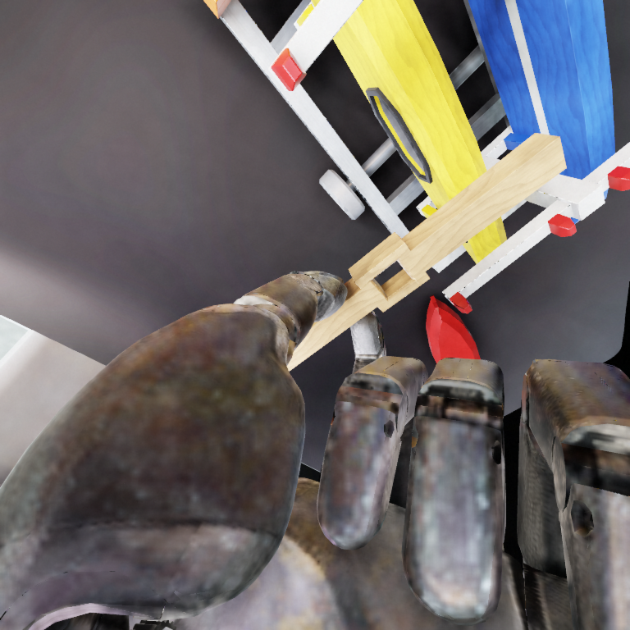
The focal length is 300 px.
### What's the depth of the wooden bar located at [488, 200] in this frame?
Depth: 11.4 cm.

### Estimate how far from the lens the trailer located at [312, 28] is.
Depth: 8.5 cm.

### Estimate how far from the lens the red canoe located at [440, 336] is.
36.5 cm or so.

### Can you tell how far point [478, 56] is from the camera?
Estimated at 20.6 cm.

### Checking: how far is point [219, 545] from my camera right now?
3.7 cm from the camera.

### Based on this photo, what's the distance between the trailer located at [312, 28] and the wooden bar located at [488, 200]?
Close to 8.3 cm.

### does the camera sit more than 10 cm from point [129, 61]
Yes.

